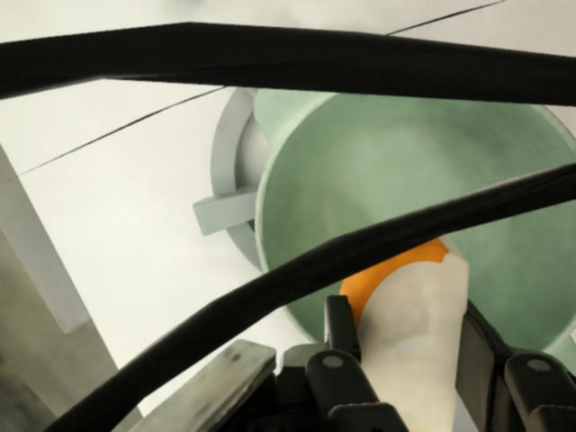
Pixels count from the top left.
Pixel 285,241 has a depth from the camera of 22.7 cm.
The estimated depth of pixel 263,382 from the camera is 10.8 cm.
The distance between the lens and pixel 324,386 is 10.7 cm.
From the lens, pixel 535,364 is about 11.7 cm away.
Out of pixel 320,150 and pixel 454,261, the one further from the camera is pixel 320,150.
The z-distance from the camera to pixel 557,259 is 20.4 cm.
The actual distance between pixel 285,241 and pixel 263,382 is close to 12.1 cm.
